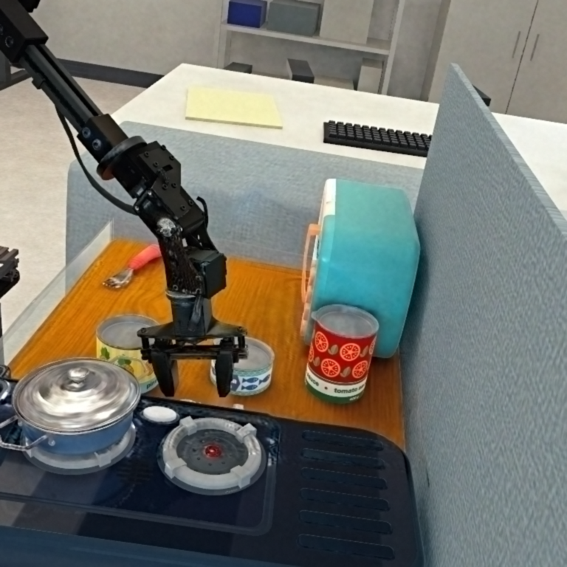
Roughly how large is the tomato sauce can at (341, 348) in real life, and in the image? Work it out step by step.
True size ≈ 10.5 cm
Endpoints: (336, 403), (346, 305)
Apparent size = √((346 - 336)² + (403 - 305)²) = 99 px
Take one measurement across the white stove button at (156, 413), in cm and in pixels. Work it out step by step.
True size ≈ 2.8 cm
Endpoints: (143, 413), (175, 413)
Apparent size = 175 - 143 = 32 px
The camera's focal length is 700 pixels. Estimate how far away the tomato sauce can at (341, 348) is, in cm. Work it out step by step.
Depth = focal length × true size / apparent size = 700 × 10.5 / 99 = 74.2 cm
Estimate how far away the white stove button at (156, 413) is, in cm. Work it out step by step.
Depth = focal length × true size / apparent size = 700 × 2.8 / 32 = 61.2 cm
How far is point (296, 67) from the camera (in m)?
2.28
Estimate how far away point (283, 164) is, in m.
1.09
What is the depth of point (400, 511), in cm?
55.0
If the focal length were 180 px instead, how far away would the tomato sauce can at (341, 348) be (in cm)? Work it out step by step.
Depth = focal length × true size / apparent size = 180 × 10.5 / 99 = 19.1 cm
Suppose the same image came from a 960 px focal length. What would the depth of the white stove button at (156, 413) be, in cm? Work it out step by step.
Depth = focal length × true size / apparent size = 960 × 2.8 / 32 = 84.0 cm
